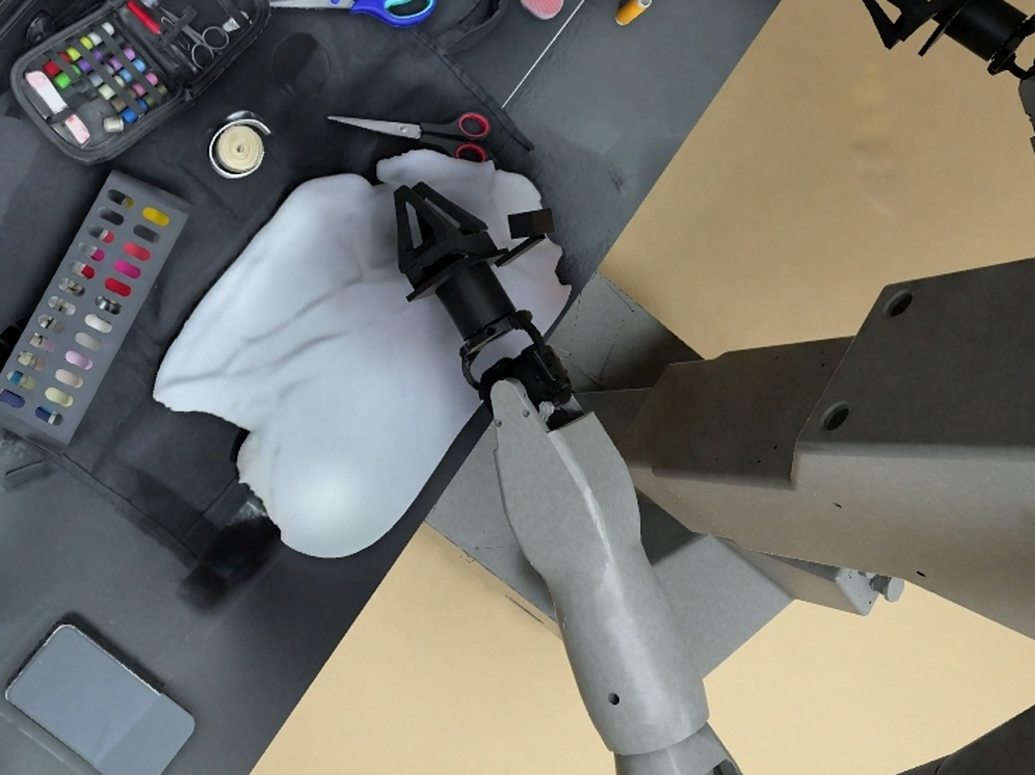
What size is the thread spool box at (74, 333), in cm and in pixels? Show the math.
Actual size ≈ 24.8 cm
Opposite edges: (20, 434), (154, 186)
Apparent size = sqrt((154 - 20)^2 + (434 - 186)^2) = 282 px
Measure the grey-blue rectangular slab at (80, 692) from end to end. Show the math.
Actual size ≈ 16.2 cm
Opposite edges: (31, 654), (169, 761)
Apparent size = sqrt((169 - 31)^2 + (761 - 654)^2) = 175 px
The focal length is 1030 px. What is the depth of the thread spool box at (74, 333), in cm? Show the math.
Distance = focal length * actual size / apparent size = 1030 * 24.8 / 282 = 90.6 cm
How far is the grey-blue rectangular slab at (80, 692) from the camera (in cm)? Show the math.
Distance = focal length * actual size / apparent size = 1030 * 16.2 / 175 = 95.3 cm
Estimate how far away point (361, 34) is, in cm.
110.8
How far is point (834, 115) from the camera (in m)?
2.19
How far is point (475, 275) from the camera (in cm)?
93.7
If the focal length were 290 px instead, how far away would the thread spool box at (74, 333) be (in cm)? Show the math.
Distance = focal length * actual size / apparent size = 290 * 24.8 / 282 = 25.5 cm
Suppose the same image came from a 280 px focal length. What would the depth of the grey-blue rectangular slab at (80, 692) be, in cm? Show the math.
Distance = focal length * actual size / apparent size = 280 * 16.2 / 175 = 25.9 cm
